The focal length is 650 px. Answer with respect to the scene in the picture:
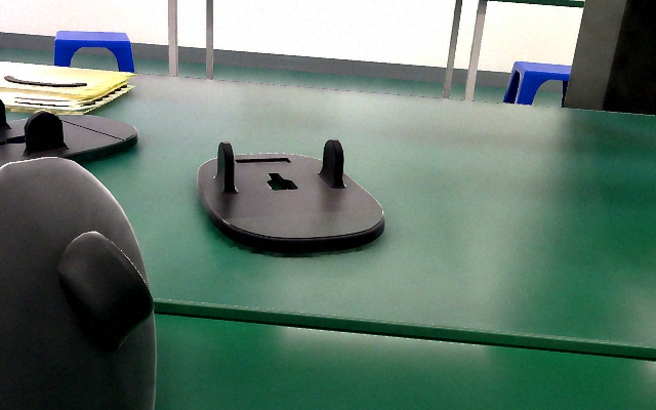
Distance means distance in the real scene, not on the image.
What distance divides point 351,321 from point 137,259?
0.260ft

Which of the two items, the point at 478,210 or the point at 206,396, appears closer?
the point at 206,396

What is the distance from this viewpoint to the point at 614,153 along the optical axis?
19.00 inches

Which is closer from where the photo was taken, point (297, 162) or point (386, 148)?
point (297, 162)

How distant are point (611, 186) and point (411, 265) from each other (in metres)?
0.194

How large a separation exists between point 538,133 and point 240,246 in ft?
1.066

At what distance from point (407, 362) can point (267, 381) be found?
0.160 ft

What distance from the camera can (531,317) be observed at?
0.807 feet

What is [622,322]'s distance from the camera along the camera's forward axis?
247 mm

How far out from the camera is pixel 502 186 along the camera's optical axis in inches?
15.41

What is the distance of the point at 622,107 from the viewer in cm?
86.3

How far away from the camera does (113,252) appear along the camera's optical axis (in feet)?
0.509

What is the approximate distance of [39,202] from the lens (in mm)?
158

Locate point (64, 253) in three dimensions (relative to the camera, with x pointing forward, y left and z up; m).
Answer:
(0.154, 0.063, -0.012)

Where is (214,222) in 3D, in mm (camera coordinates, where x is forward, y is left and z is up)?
(299, 52, -8)

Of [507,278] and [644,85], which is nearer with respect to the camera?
[507,278]

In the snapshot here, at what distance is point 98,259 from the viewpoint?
0.153 meters
